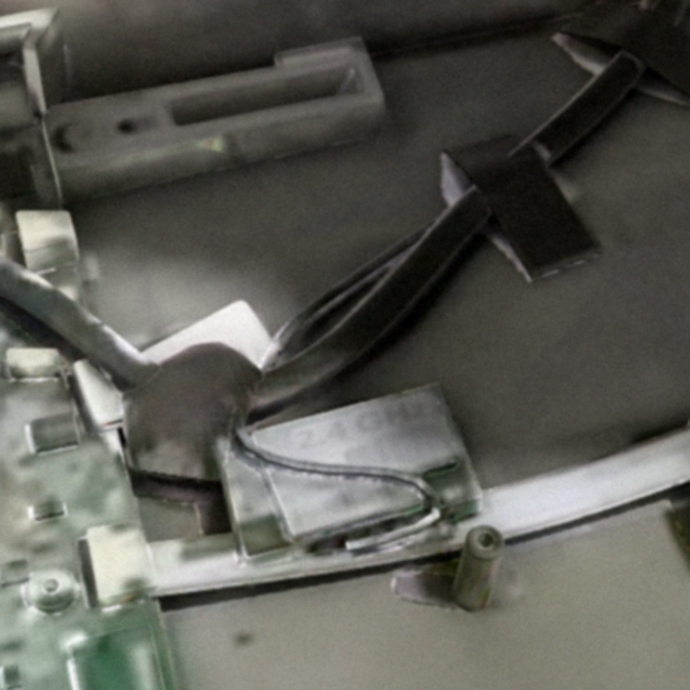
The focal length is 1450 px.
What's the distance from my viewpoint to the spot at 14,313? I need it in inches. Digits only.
7.8
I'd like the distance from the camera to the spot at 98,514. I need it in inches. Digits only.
7.0
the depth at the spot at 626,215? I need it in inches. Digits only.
8.7
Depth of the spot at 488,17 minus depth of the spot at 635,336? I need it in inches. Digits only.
1.4
